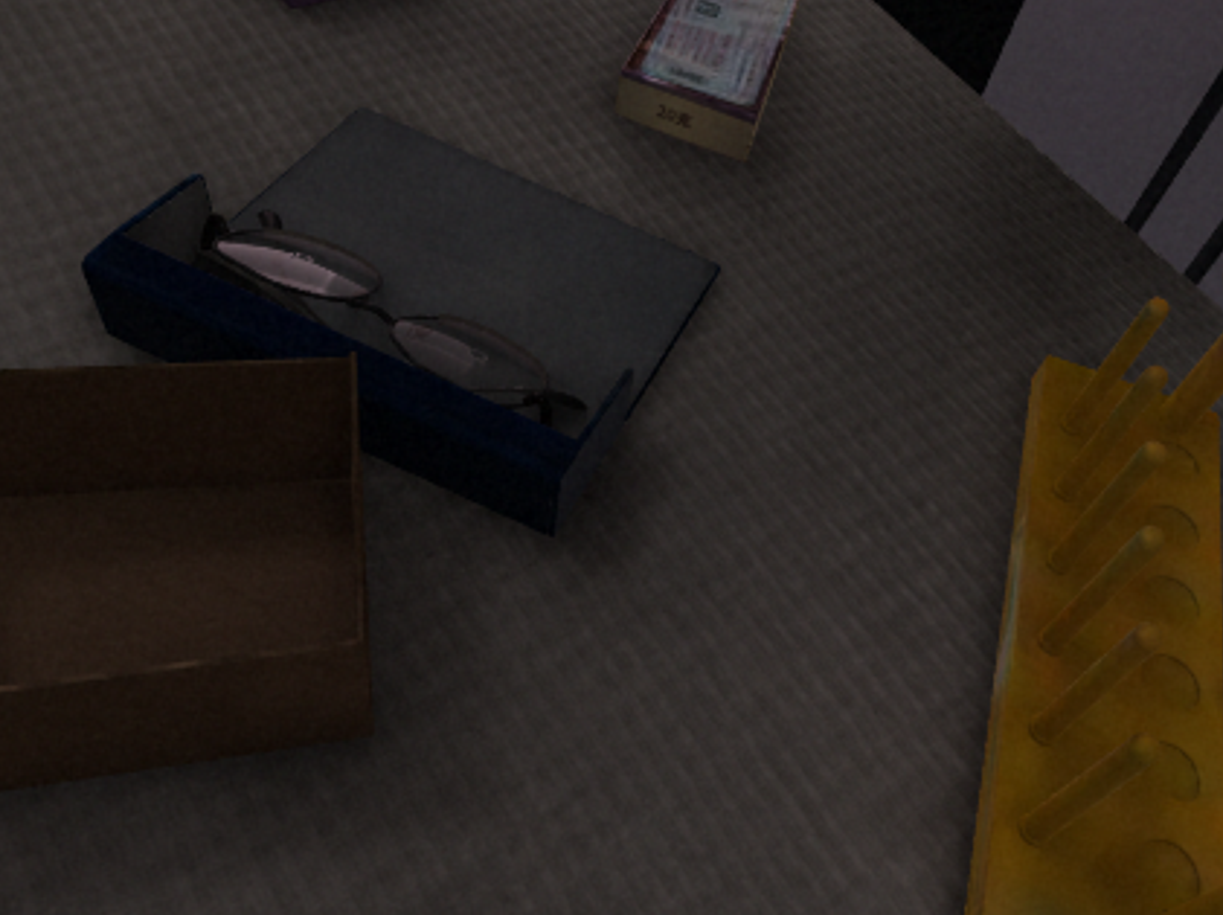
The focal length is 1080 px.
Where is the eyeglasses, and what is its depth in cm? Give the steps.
Position in the image: (271, 248)
Endpoints: (206, 223), (583, 412)
Size in pixels = √((583 − 206)² + (412 − 223)²) = 422 px
True size ≈ 13.4 cm
Distance from the camera = focal length × true size / size in pixels = 1080 × 13.4 / 422 = 34.3 cm
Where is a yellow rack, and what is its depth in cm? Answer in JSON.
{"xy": [1131, 852], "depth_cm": 30.3}
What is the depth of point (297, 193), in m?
0.388
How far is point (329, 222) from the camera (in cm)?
38.4
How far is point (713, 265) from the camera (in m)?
0.414
